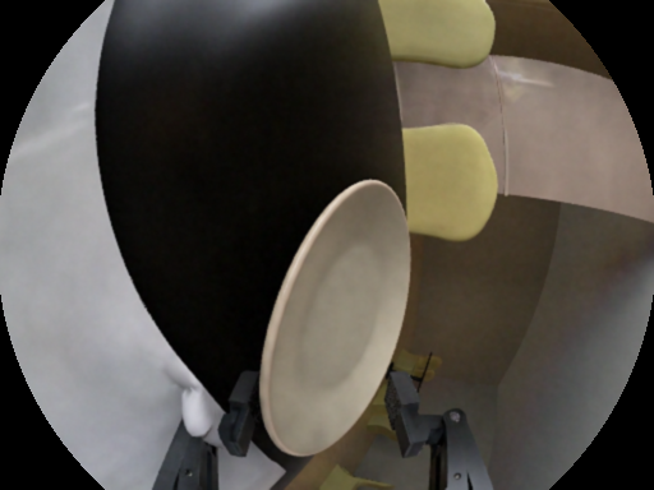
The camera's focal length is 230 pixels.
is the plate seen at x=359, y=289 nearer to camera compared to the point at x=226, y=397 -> No
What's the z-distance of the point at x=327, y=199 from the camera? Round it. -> 12 centimetres
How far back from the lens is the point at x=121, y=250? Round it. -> 4 centimetres
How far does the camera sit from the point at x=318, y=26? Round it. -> 9 centimetres
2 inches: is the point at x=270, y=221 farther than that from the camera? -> Yes
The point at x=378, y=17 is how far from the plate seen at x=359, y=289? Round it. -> 29 centimetres
